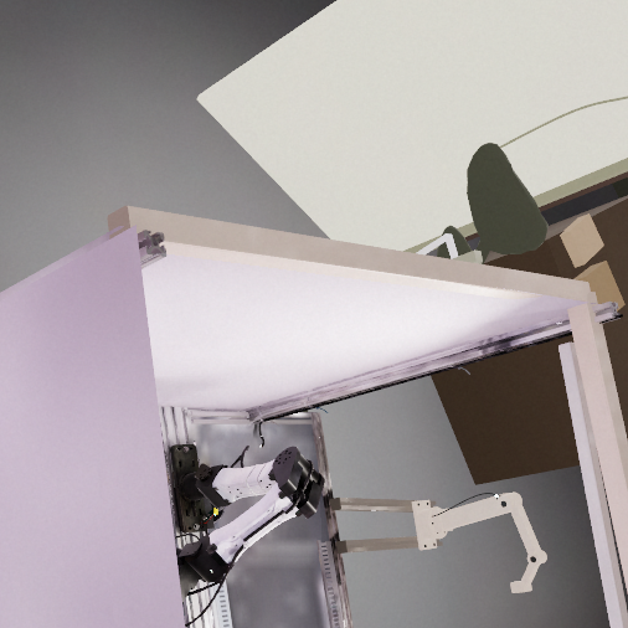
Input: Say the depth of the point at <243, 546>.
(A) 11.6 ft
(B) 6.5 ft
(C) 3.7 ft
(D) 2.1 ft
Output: B
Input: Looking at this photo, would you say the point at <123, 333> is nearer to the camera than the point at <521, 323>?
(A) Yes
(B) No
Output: A
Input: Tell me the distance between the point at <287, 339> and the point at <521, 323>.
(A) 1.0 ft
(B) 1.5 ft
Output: B
